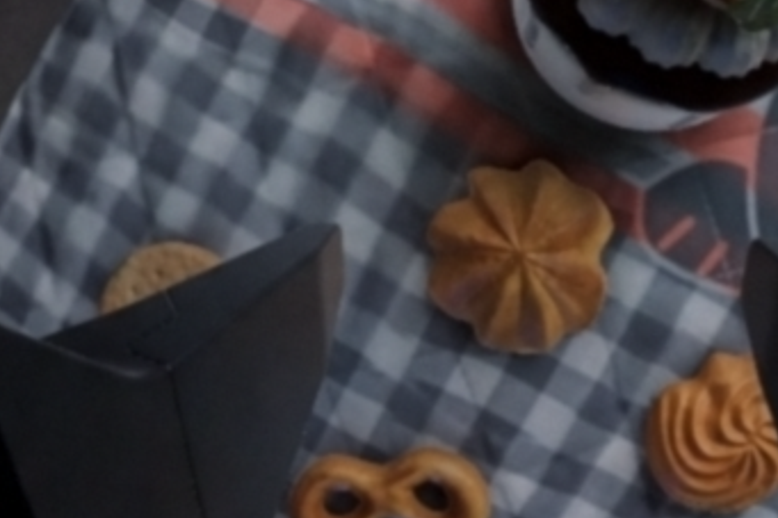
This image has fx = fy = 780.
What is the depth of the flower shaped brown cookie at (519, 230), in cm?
17.8
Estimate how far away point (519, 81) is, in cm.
18.3
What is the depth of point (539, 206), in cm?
16.9
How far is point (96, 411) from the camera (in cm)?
4.8
